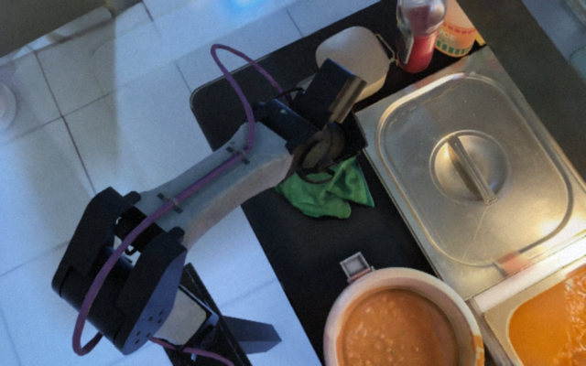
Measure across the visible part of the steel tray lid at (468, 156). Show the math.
Real size ≈ 34.0 cm
Opposite edges: (422, 78), (531, 264)
Size in pixels = sqrt((531 - 422)^2 + (264 - 78)^2) = 216 px
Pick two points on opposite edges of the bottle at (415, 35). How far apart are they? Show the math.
Real size ≈ 6.3 cm
Opposite edges: (395, 35), (437, 36)
Size in pixels = sqrt((437 - 395)^2 + (36 - 35)^2) = 42 px
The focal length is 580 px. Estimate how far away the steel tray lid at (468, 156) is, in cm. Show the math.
Depth = focal length * real size / size in pixels = 580 * 34.0 / 216 = 91.3 cm
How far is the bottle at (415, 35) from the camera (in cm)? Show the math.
Depth = focal length * real size / size in pixels = 580 * 6.3 / 42 = 87.0 cm
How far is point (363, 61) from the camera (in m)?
0.933
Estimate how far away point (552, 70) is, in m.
0.567
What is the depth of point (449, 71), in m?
0.964
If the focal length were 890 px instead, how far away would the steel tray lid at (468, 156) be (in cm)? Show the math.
Depth = focal length * real size / size in pixels = 890 * 34.0 / 216 = 140.1 cm
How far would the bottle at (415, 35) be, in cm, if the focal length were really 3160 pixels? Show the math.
Depth = focal length * real size / size in pixels = 3160 * 6.3 / 42 = 474.0 cm
